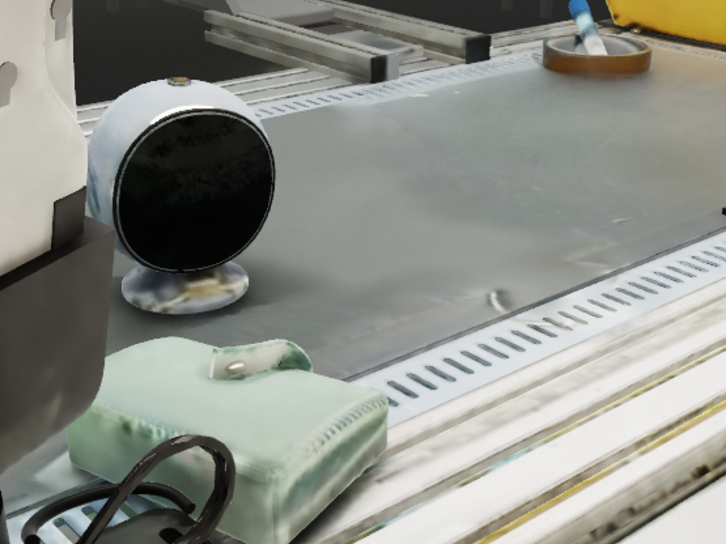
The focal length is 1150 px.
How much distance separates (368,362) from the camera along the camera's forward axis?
0.504 meters

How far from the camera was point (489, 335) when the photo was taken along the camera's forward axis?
21.04 inches

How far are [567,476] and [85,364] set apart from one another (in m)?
0.225

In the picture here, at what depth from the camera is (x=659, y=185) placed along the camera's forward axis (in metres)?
0.725

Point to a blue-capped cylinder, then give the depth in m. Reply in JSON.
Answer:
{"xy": [584, 21], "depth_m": 1.040}

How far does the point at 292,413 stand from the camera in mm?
398

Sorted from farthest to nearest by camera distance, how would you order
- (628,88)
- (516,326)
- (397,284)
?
(628,88)
(397,284)
(516,326)

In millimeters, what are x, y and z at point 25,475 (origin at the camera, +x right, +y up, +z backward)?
(-124, -75, -423)

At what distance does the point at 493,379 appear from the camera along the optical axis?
1.624ft

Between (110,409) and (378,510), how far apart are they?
3.95 inches

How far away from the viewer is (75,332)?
0.807 feet

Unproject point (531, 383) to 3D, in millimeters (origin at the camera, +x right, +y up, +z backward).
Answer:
(74, -49, -499)

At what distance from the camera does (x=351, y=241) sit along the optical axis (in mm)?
635

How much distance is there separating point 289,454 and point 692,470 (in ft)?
0.596

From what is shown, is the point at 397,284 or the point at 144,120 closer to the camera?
the point at 144,120

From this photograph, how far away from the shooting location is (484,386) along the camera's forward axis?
48.6 cm

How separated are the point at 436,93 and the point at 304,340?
45.1cm

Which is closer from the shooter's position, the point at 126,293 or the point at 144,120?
the point at 144,120
